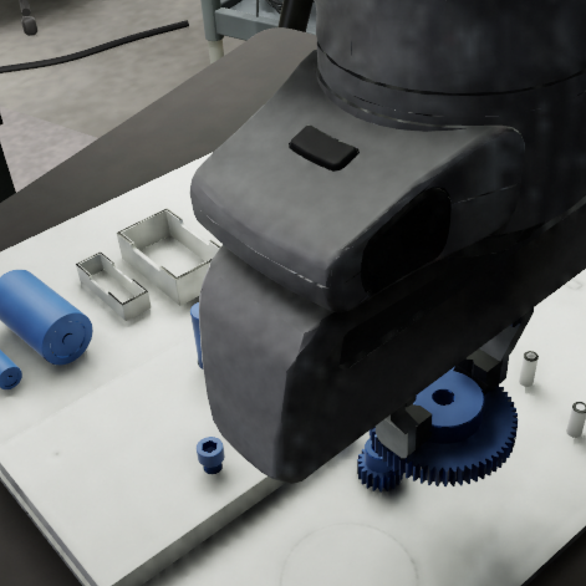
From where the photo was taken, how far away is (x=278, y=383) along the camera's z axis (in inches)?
9.92

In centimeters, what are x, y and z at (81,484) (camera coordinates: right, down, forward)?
(-10.0, 9.1, 41.1)

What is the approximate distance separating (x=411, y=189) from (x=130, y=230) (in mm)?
357

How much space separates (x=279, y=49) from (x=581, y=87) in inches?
23.56

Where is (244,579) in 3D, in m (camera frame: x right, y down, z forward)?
(-0.022, 0.127, 0.383)

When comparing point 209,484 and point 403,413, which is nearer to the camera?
point 403,413

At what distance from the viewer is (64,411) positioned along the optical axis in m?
0.449

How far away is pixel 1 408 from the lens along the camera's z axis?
471 mm

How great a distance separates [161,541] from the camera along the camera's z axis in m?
0.385

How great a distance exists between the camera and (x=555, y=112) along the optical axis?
0.781 feet

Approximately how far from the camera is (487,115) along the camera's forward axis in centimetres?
23.4

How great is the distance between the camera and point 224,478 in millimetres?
410

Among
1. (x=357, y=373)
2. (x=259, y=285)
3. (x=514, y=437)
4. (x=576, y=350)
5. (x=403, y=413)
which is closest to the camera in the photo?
(x=259, y=285)

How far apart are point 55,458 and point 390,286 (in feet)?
0.789

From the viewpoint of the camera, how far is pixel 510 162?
0.239 m

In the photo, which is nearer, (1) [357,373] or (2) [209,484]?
(1) [357,373]

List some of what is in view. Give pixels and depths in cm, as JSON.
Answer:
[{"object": "large blue cylinder", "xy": [20, 314], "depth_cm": 48.7}, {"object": "small blue cylinder", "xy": [9, 376], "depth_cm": 47.7}]

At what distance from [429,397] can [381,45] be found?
0.173 metres
